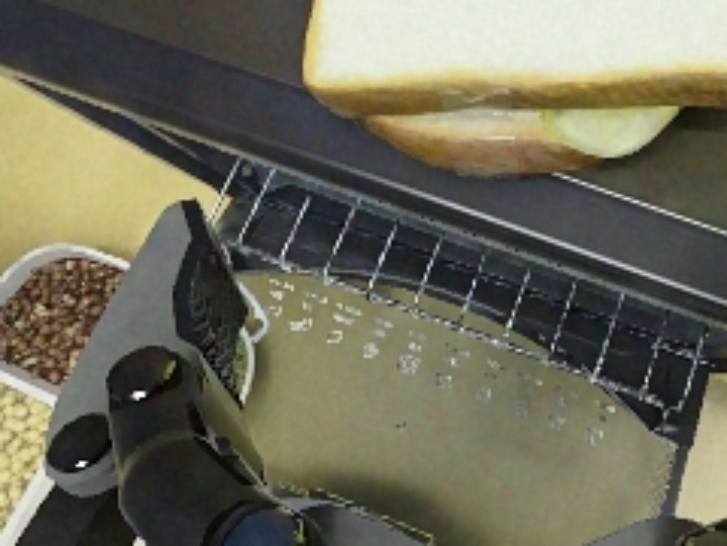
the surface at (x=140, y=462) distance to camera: 3.0 inches
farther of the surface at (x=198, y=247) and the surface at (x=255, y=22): the surface at (x=255, y=22)
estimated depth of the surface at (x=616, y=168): 6.1 inches
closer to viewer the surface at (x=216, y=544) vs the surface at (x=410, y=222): the surface at (x=216, y=544)
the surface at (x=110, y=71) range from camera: 8.1 inches
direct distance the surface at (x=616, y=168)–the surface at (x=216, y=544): 5.1 inches
